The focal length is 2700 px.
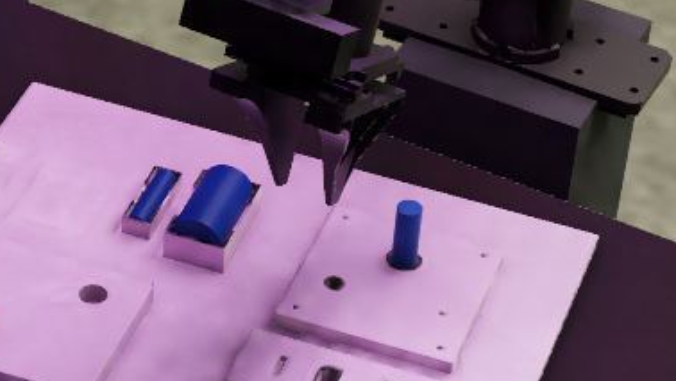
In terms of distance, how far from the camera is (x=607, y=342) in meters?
1.62

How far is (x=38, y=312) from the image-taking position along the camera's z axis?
1.57 metres

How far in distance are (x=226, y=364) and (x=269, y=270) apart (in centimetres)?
8.7

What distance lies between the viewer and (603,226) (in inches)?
66.99

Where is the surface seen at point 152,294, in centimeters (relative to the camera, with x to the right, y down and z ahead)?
(-11.0, 6.2, 160.1)

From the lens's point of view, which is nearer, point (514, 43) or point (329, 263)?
point (329, 263)

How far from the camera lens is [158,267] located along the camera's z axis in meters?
1.63

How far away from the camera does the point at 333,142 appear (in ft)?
4.93

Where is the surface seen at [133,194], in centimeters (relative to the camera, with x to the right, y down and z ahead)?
(-12.8, 0.2, 168.4)

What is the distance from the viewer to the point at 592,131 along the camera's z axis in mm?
1822

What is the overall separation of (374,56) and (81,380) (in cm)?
24.8

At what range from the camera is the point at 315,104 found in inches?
57.46

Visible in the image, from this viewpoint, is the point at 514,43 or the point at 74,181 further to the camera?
the point at 514,43

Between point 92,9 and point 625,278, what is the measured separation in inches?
61.46

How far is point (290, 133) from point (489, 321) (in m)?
0.17

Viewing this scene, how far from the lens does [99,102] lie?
5.749 ft

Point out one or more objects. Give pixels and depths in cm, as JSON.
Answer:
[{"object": "large blue cylinder", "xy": [210, 203], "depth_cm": 162.9}]
